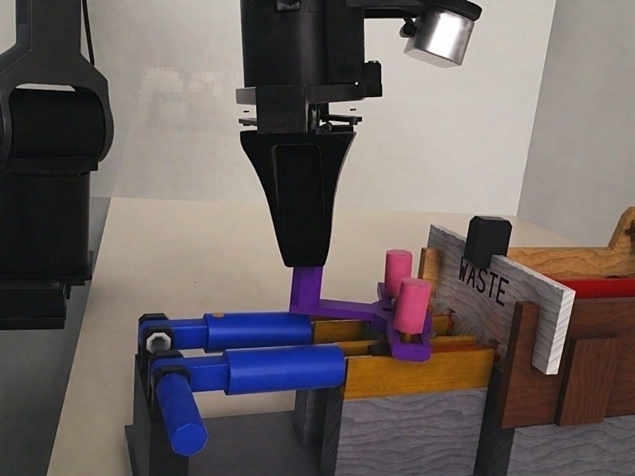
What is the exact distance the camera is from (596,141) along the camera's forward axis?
1.007 meters

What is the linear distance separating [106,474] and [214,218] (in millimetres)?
627

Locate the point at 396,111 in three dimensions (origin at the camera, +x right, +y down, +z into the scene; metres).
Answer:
(0.130, -0.207, 1.113)

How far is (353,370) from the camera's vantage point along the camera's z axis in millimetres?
335

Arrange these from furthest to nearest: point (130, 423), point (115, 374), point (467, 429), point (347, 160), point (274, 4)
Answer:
1. point (347, 160)
2. point (115, 374)
3. point (130, 423)
4. point (467, 429)
5. point (274, 4)

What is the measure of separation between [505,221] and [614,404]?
0.118 meters

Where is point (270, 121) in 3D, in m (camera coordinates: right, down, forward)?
(-0.019, -0.047, 0.273)

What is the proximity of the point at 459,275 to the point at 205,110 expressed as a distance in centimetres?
71.7

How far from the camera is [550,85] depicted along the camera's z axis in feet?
3.691

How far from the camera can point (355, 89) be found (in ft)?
1.082

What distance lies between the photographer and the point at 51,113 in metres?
0.542

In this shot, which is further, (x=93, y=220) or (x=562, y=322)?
(x=93, y=220)

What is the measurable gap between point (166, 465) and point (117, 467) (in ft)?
0.256

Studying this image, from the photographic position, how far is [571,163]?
3.493ft

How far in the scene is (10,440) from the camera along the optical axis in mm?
1122

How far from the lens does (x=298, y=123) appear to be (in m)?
0.272

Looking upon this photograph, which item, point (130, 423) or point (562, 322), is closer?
point (562, 322)
